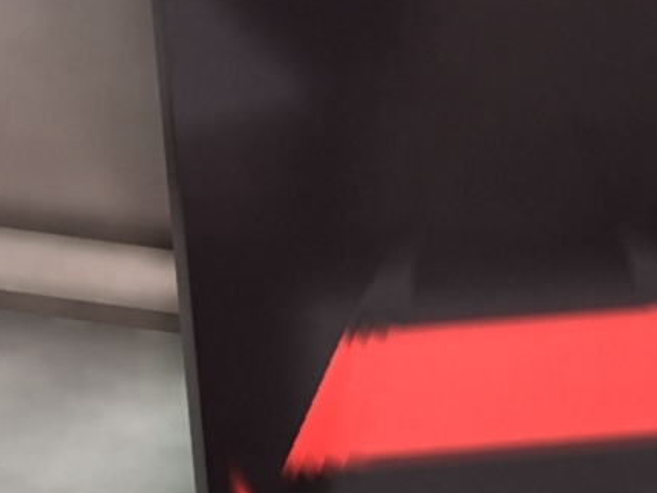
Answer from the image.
Input: What is the depth value of the spot at (585, 303)? Roughly is fine.
Output: 15 cm
Input: Give the depth of the spot at (562, 349) relative to the camera. Roughly is fine.
Output: 15 cm
Input: So how far away from us is the spot at (524, 112) in this picture? Roughly is fine.
Output: 15 cm
Input: Compute the depth of the spot at (613, 352) in camera coordinates. Roughly is fine.
Output: 15 cm
Input: please estimate depth for the spot at (268, 230)
Roughly is fine.
Output: 15 cm
Input: Say the depth of the spot at (519, 89). Roughly is fine.
Output: 15 cm
Input: I'd like to know the distance between the spot at (547, 303) and the spot at (268, 230). Roughly is fine.
Output: 3 cm
Input: please estimate depth for the spot at (547, 303)
Roughly is fine.
Output: 15 cm
